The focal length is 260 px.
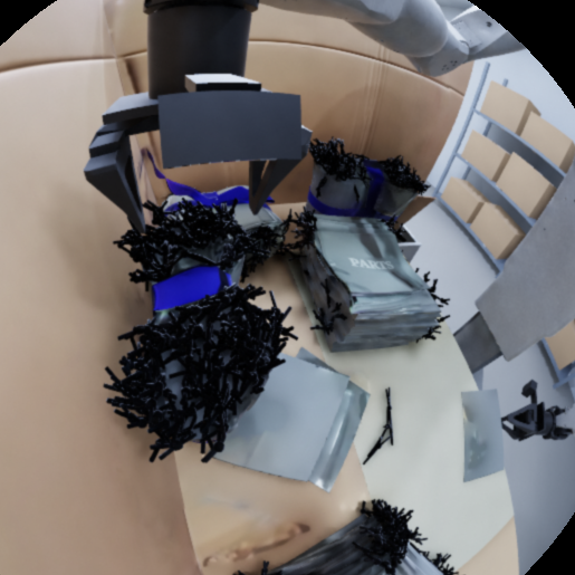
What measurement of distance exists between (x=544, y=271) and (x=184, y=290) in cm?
59.0

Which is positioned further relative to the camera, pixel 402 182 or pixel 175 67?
pixel 402 182

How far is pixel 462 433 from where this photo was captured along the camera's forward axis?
0.355 m

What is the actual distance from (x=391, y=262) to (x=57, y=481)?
20.17 inches

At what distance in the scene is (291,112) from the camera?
6.7 centimetres

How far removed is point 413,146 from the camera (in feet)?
2.148

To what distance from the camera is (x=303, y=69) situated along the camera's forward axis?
42.2cm

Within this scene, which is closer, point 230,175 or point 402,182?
point 402,182

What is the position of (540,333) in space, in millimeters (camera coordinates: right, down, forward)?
(502, 71, 324)

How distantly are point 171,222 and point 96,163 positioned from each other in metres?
0.189

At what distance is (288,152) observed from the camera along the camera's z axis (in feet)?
0.238

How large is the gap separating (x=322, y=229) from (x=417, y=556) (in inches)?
20.81

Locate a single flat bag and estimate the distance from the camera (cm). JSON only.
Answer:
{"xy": [476, 435], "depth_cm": 35.0}

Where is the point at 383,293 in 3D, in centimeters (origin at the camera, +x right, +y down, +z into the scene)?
(13.9, 0.6, 35.3)

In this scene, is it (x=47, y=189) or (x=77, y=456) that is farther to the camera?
(x=47, y=189)

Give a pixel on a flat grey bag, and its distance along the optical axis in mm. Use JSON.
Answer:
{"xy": [334, 442], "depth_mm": 332}

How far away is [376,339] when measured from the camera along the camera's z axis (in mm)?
411

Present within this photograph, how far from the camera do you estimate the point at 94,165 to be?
0.330 ft

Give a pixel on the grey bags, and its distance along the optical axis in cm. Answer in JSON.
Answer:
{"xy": [341, 571], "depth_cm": 15.7}

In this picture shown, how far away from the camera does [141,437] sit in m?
0.215
